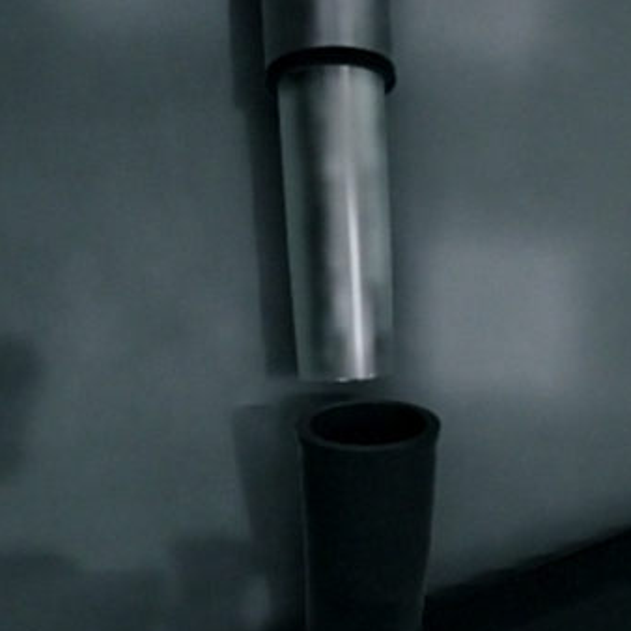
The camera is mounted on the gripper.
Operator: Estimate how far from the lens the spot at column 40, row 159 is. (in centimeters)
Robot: ~20.3 centimetres
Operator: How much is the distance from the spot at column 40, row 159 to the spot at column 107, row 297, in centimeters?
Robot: ~4.8 centimetres
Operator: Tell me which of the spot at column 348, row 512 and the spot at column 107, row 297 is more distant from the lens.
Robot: the spot at column 107, row 297
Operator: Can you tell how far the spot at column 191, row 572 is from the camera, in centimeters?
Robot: ~20.6 centimetres
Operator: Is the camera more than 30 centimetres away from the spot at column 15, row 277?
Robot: no
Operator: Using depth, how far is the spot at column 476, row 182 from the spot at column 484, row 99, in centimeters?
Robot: ~3.0 centimetres
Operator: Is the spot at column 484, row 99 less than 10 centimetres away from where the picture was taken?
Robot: no
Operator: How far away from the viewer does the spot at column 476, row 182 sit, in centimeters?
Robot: ~21.7 centimetres
